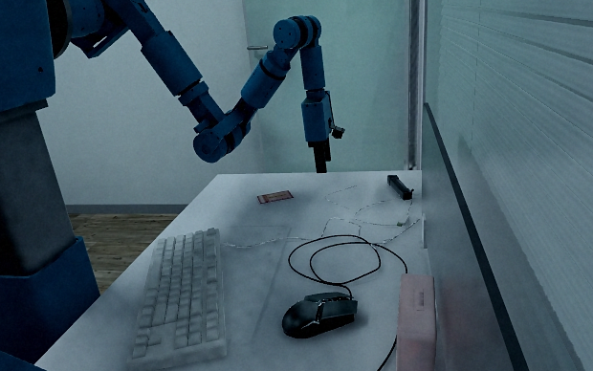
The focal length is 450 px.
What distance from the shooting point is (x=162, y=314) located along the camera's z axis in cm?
68.0

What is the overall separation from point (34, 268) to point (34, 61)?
329 mm

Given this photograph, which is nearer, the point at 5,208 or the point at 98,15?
the point at 5,208

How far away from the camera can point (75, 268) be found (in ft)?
2.625

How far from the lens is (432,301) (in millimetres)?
578

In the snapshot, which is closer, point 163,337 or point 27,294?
point 163,337

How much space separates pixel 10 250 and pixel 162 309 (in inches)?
10.32

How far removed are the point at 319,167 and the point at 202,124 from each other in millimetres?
286

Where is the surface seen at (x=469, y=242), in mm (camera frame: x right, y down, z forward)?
(146, 48, 378)

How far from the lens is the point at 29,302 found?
726 millimetres

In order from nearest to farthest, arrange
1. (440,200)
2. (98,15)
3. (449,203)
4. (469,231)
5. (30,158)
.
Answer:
1. (469,231)
2. (449,203)
3. (440,200)
4. (30,158)
5. (98,15)

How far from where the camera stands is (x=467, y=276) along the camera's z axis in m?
0.389

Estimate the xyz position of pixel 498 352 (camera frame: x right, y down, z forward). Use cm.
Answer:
(12.6, 10.4, 27.6)

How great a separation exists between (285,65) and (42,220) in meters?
0.559

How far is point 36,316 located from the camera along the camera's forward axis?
734 mm

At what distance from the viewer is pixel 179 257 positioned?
32.96 inches

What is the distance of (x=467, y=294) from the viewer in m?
0.390
